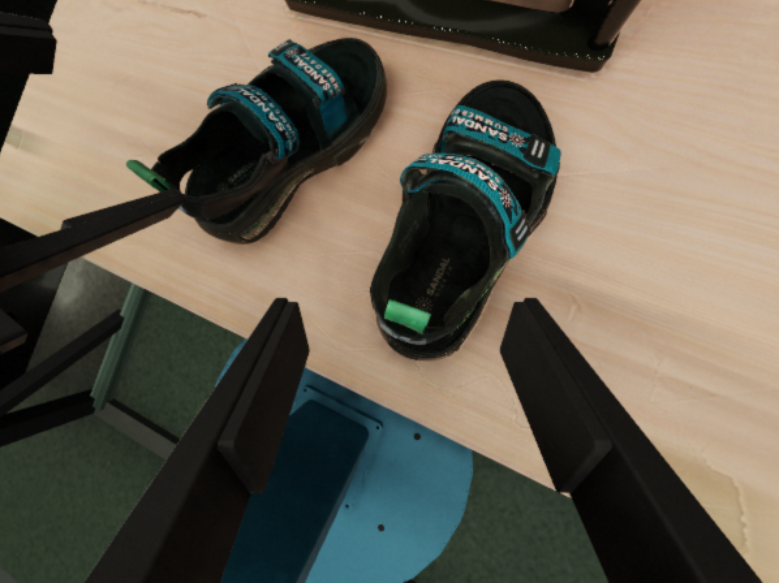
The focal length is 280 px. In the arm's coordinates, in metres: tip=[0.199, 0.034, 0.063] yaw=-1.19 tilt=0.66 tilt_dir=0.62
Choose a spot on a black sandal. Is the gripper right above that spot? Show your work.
Black sandal: pixel (486, 199)
Spot straight below the gripper: (413, 318)
Offset right in the picture ~ 0.032 m
Offset up in the picture ~ 0.052 m
Picture right, in the arm's axes = (cos(yaw), sin(yaw)) = (cos(-1.19), sin(-1.19)) = (0.372, -0.928)
Picture up, in the arm's axes = (-sin(yaw), cos(yaw)) = (0.928, 0.372)
Move = offset right * picture right + offset up * picture up = 0.032 * (0.372, -0.928) + 0.052 * (0.928, 0.372) = (0.060, -0.010) m
Goal = tip + move = (0.199, 0.034) + (0.060, -0.010) = (0.259, 0.024) m
Length of the move = sqrt(0.060**2 + (-0.010)**2) = 0.061 m
Lined up (within 0.02 m)? 0.061 >= 0.02, so no
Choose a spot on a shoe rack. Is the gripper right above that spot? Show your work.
Shoe rack: pixel (571, 48)
Spot straight below the gripper: (413, 318)
Offset right in the picture ~ 0.101 m
Offset up in the picture ~ 0.178 m
Picture right, in the arm's axes = (cos(yaw), sin(yaw)) = (cos(-1.19), sin(-1.19)) = (0.372, -0.928)
Picture up, in the arm's axes = (-sin(yaw), cos(yaw)) = (0.928, 0.372)
Move = offset right * picture right + offset up * picture up = 0.101 * (0.372, -0.928) + 0.178 * (0.928, 0.372) = (0.203, -0.028) m
Goal = tip + move = (0.199, 0.034) + (0.203, -0.028) = (0.402, 0.006) m
Length of the move = sqrt(0.203**2 + (-0.028)**2) = 0.205 m
Lined up (within 0.02 m)? 0.205 >= 0.02, so no
